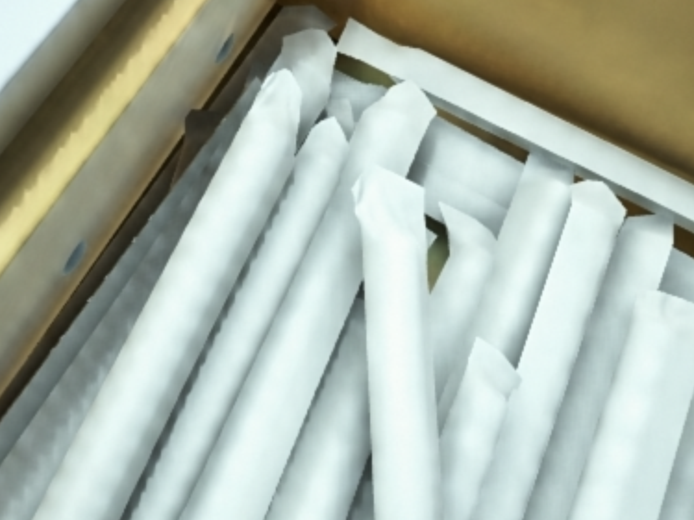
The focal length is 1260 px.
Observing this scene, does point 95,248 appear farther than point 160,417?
Yes

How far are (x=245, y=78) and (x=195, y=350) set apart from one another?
89mm

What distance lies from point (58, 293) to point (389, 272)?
0.07 m

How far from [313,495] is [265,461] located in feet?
0.04

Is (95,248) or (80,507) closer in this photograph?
(80,507)

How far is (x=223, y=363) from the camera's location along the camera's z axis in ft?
0.81

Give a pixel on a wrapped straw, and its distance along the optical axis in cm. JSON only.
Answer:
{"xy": [396, 478], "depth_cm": 22.7}

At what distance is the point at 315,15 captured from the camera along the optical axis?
327 millimetres

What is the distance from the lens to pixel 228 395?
0.804 feet

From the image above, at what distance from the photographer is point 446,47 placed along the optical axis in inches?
12.82

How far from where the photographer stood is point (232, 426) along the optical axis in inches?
9.64

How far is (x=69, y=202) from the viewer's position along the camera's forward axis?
8.23 inches

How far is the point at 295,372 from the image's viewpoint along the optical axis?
0.25m

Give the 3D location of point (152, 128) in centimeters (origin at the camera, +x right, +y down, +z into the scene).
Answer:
(-3.8, -2.6, 25.3)

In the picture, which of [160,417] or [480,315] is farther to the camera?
[480,315]

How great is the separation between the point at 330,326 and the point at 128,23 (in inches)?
3.03

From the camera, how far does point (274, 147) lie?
0.26m

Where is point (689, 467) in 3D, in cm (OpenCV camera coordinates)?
(7.9, 4.8, 28.4)
